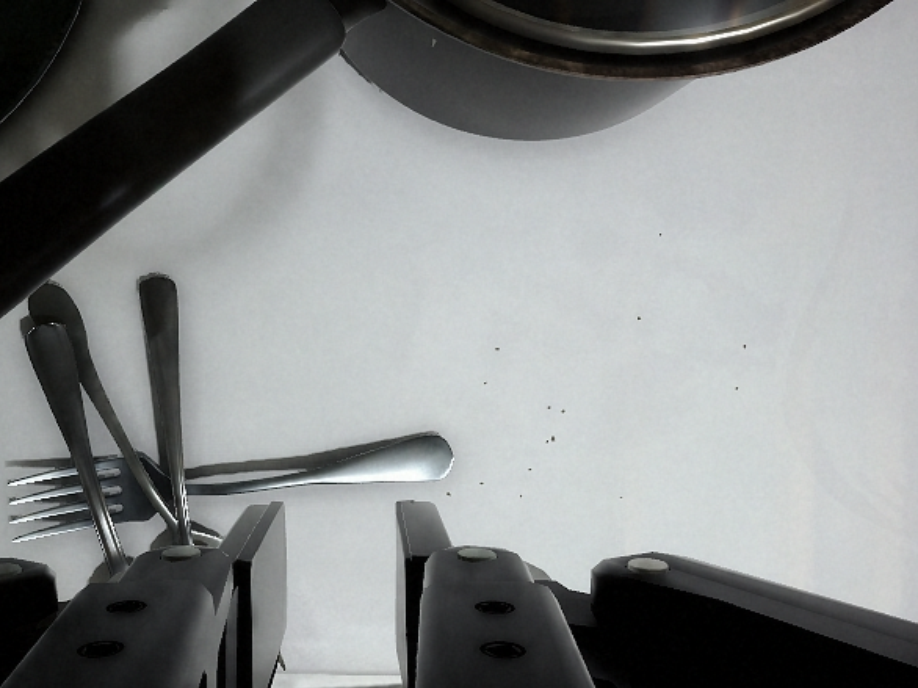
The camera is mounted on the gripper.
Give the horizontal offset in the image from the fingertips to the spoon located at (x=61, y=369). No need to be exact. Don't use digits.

Left by eleven centimetres.

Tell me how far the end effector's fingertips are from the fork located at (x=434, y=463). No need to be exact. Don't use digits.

Twenty centimetres.

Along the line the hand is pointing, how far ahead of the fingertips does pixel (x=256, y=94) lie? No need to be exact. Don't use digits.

Eight centimetres.

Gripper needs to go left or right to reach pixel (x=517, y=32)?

Right.

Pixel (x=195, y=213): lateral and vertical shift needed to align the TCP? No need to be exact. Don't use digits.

Left by six centimetres; up by nine centimetres.

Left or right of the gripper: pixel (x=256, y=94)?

Left.

